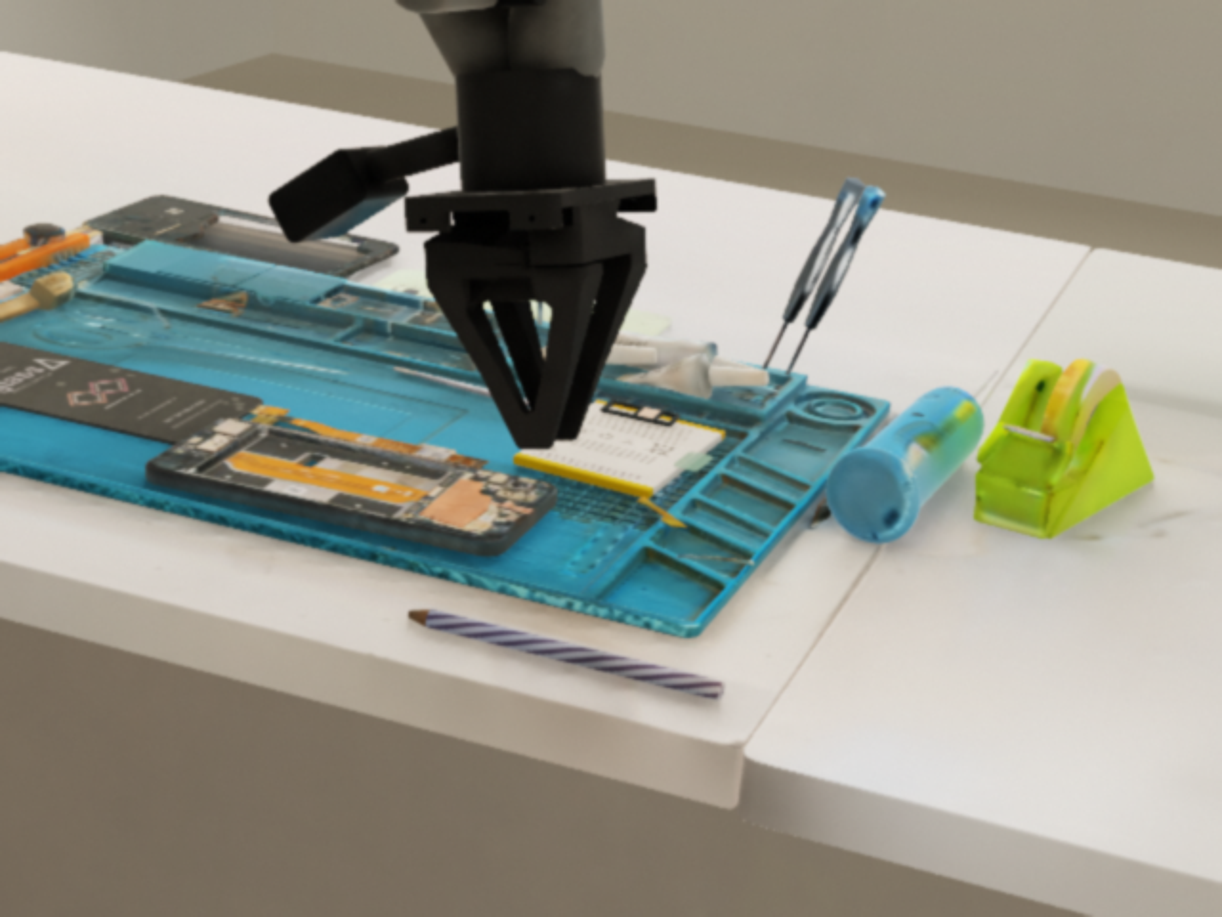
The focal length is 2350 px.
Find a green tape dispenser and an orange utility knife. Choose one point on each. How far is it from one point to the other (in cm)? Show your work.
Green tape dispenser: pixel (1060, 449), depth: about 102.3 cm
Orange utility knife: pixel (20, 260), depth: about 123.9 cm
Offset in the image plane: about 51.6 cm
Depth offset = 123.9 - 102.3 = 21.6 cm
Straight-line distance = sqrt(offset in the image plane^2 + depth offset^2) = sqrt(51.6^2 + 21.6^2) = 55.9 cm
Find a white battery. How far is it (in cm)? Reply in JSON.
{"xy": [646, 457], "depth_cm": 105.9}
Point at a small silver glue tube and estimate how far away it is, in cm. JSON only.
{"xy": [688, 375], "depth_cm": 113.3}
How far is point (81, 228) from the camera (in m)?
1.321
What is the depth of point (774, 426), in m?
1.122
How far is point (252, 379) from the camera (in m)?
1.129
